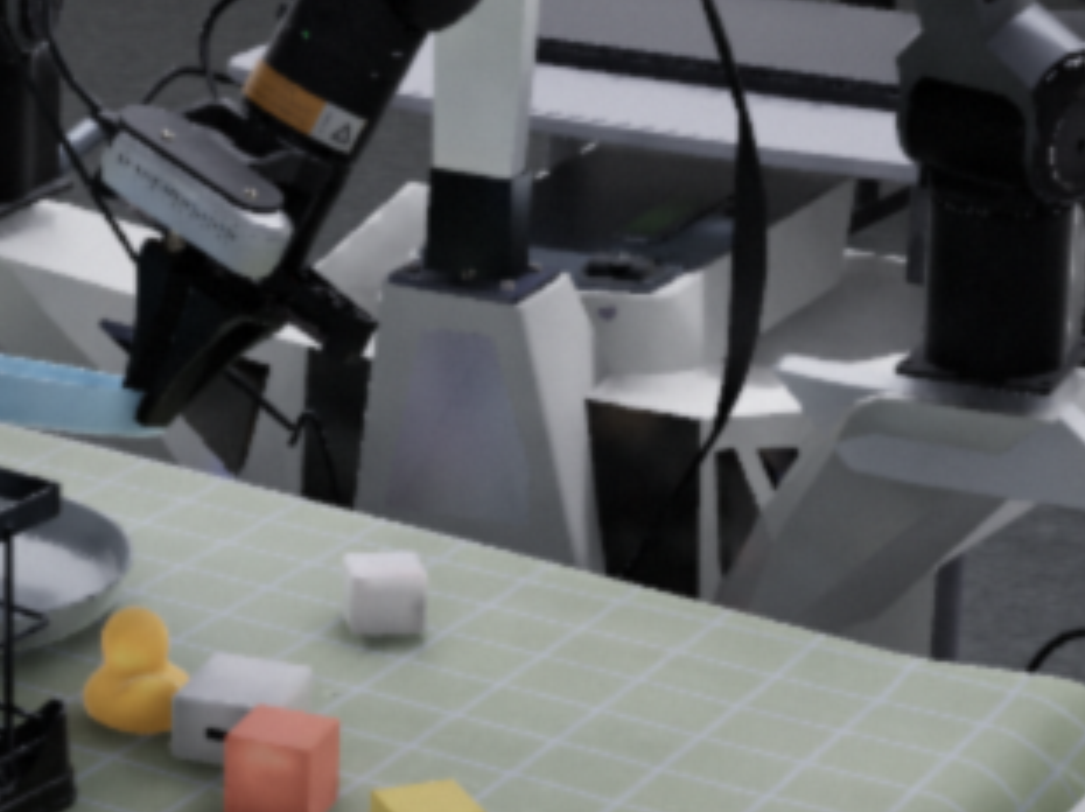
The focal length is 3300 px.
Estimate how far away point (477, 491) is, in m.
1.863
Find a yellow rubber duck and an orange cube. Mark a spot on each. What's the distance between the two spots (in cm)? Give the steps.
Yellow rubber duck: at (141, 656), depth ≈ 136.6 cm
Orange cube: at (281, 761), depth ≈ 127.0 cm
Offset across the image ≈ 6.7 cm
Depth offset = 136.6 − 127.0 = 9.6 cm
Distance = √(offset across the image² + depth offset²) = √(6.7² + 9.6²) = 11.7 cm
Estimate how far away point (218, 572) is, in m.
1.541
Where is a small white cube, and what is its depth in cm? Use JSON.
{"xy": [369, 579], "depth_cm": 146.0}
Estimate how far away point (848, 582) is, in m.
1.813
